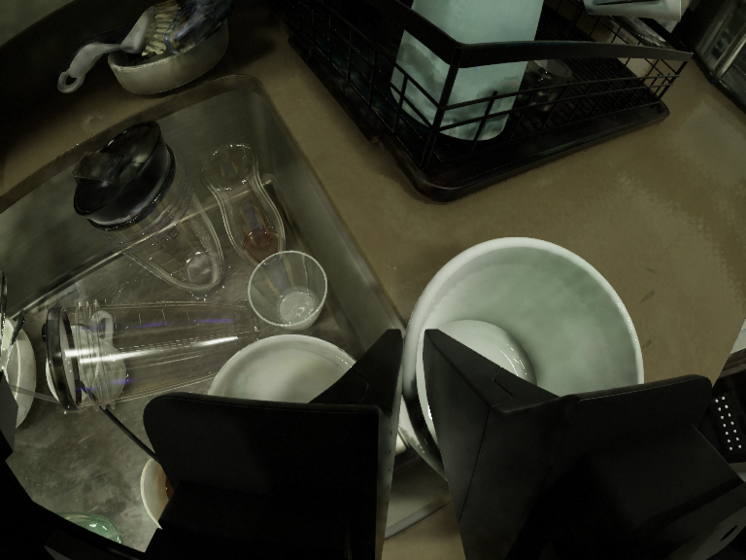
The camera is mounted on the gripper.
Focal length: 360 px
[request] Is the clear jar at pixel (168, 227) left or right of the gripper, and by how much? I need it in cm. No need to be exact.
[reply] Close to 18 cm to the left.
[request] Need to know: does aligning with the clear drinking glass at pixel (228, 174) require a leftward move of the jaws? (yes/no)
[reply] yes
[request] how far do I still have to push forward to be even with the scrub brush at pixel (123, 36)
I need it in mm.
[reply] 200 mm.
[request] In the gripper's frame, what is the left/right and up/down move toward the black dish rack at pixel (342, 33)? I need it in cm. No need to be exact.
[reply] Go 5 cm to the left and 20 cm up.
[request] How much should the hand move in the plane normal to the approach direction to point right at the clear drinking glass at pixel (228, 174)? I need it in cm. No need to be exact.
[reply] To line the gripper up with the clear drinking glass at pixel (228, 174) in its own frame, it should move 15 cm to the left and 5 cm up.
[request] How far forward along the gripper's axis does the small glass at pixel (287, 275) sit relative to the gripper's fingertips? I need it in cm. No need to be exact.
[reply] Close to 26 cm.
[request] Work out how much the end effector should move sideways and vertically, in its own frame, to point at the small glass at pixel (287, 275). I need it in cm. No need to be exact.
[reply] The sideways and vertical offset from the gripper's axis to the small glass at pixel (287, 275) is 10 cm to the left and 6 cm down.
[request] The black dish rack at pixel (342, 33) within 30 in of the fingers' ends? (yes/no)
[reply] yes
